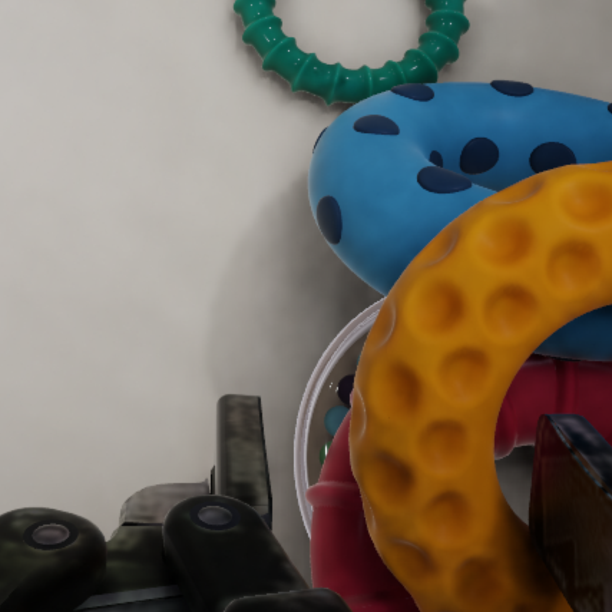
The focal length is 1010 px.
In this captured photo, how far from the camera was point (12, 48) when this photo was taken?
0.26 m

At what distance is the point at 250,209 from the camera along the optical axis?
256mm

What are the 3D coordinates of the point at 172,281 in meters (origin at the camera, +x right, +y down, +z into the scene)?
(-0.033, -0.006, 0.247)

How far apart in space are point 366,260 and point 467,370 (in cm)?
4.3

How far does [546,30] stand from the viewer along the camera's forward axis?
285mm

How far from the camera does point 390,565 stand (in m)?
0.17

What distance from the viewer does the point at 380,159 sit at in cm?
20.1

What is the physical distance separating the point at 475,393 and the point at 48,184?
134mm

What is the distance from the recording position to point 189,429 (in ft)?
0.78

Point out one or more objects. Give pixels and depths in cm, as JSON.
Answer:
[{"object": "dark green ring", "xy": [318, 80], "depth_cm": 25.8}, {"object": "orange ring", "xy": [460, 571], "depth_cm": 16.9}]

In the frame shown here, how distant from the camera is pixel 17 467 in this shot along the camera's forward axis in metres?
0.23

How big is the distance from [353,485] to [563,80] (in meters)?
0.14

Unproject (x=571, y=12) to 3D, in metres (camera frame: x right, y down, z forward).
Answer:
(0.075, -0.083, 0.288)

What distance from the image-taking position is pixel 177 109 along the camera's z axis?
0.26 meters
